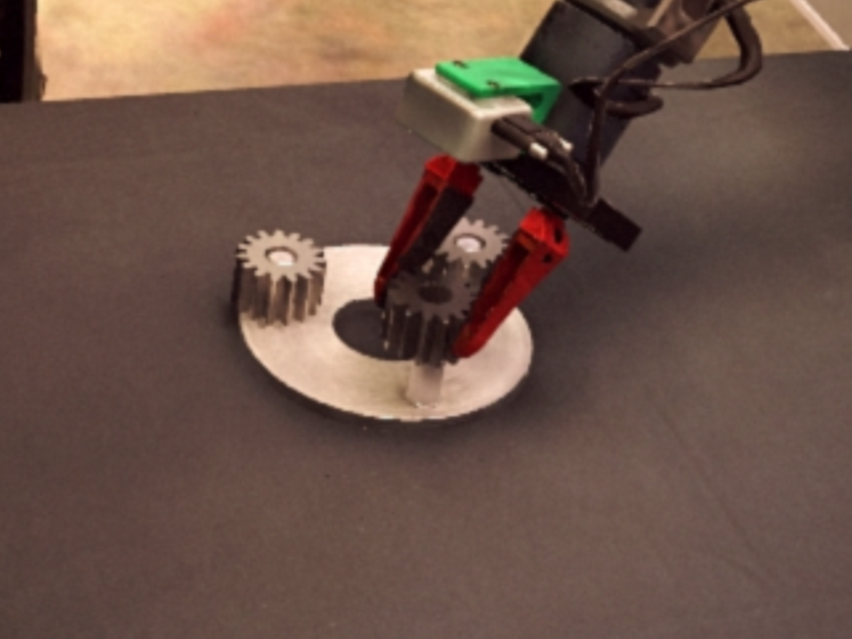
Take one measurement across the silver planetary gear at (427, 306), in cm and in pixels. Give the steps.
True size ≈ 4.1 cm
Edge pixels: (413, 357), (438, 270)
Size in pixels = √((438 - 413)² + (357 - 270)²) = 91 px
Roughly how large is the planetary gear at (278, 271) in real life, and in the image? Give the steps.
True size ≈ 4.3 cm
Edge pixels: (272, 325), (283, 236)
Size in pixels = √((283 - 272)² + (325 - 236)²) = 90 px
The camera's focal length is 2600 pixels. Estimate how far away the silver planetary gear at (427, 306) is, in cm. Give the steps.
Depth = focal length × true size / size in pixels = 2600 × 4.1 / 91 = 117.1 cm
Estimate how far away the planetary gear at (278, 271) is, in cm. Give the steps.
Depth = focal length × true size / size in pixels = 2600 × 4.3 / 90 = 124.2 cm
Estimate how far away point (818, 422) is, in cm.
120.3
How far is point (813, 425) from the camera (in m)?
1.20
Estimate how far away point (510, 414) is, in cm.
117.7
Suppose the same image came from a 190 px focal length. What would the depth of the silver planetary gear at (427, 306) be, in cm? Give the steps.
Depth = focal length × true size / size in pixels = 190 × 4.1 / 91 = 8.6 cm
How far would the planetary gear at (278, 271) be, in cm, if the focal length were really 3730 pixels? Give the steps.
Depth = focal length × true size / size in pixels = 3730 × 4.3 / 90 = 178.2 cm
